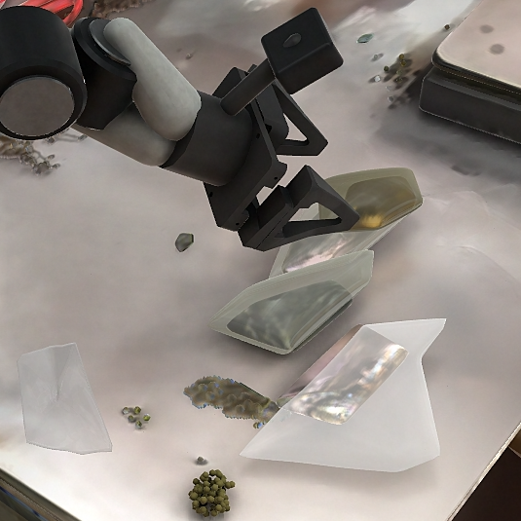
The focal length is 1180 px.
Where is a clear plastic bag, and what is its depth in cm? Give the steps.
Pixel: (80, 425)
Opposite edges: (22, 407), (94, 396)
Apparent size = √((94 - 22)² + (407 - 396)²) = 73 px
True size ≈ 5.0 cm
Distance = focal length · true size / apparent size = 1180 · 5.0 / 73 = 80.8 cm
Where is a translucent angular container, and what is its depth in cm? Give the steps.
Pixel: (291, 316)
Opposite edges: (224, 333), (366, 286)
Apparent size = √((366 - 224)² + (333 - 286)²) = 150 px
True size ≈ 11.2 cm
Distance = focal length · true size / apparent size = 1180 · 11.2 / 150 = 88.1 cm
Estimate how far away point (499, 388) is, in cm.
82.6
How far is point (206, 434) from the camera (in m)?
0.809
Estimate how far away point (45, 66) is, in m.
0.685
